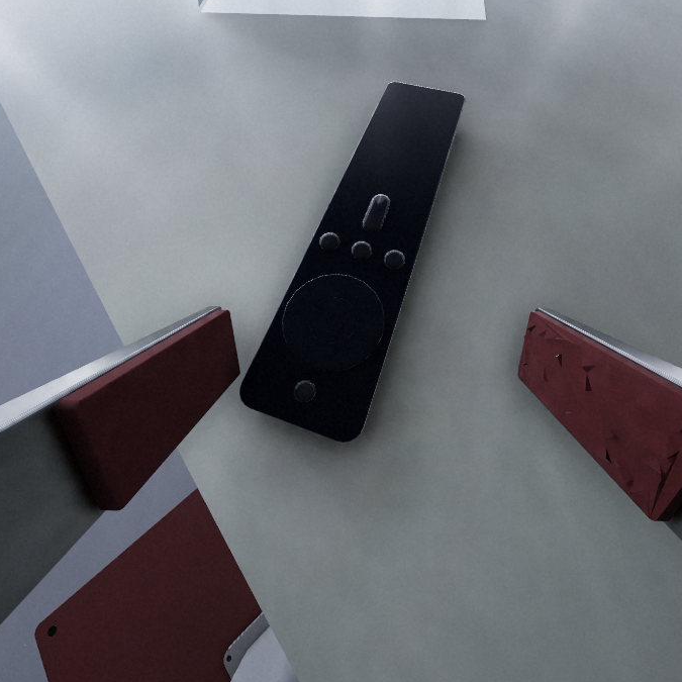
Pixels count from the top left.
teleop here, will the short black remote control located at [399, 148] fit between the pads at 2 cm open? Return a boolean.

False

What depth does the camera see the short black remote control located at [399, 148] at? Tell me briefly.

Maybe 10.8 cm.

